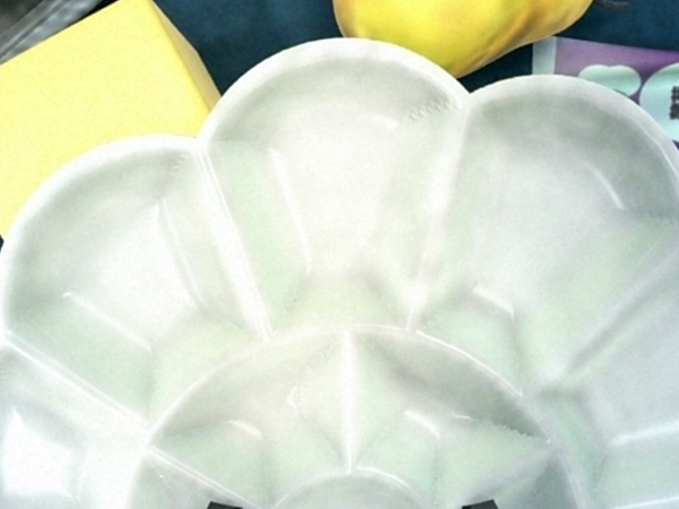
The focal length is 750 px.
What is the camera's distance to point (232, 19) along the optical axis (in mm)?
282

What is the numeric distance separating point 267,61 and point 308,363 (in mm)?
58

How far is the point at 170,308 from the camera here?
150 mm

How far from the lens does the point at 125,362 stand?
14.6 centimetres

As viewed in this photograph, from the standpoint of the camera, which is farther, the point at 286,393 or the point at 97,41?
the point at 97,41

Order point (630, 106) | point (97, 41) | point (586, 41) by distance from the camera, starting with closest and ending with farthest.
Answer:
point (630, 106)
point (97, 41)
point (586, 41)

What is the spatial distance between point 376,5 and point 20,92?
0.106 m

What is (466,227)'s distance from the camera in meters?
0.144

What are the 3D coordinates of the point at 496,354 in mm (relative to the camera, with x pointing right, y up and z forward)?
(30, -19, 141)

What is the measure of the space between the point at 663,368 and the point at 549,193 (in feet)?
0.138

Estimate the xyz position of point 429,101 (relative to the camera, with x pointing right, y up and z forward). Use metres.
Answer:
(0.017, 0.029, 0.141)

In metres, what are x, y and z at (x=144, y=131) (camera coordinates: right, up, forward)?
(-0.056, 0.035, 0.215)

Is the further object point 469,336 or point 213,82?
point 213,82

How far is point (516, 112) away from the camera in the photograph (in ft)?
0.464

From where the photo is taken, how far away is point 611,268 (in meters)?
0.142

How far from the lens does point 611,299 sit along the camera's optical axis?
0.139m

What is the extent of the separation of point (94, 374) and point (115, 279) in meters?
0.019

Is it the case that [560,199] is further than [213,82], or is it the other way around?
[213,82]

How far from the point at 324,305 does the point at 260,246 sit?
17 mm

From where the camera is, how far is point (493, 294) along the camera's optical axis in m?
0.148

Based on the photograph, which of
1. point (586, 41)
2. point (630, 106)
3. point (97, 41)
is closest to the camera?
point (630, 106)

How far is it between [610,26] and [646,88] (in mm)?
31

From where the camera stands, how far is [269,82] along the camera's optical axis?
0.456 feet
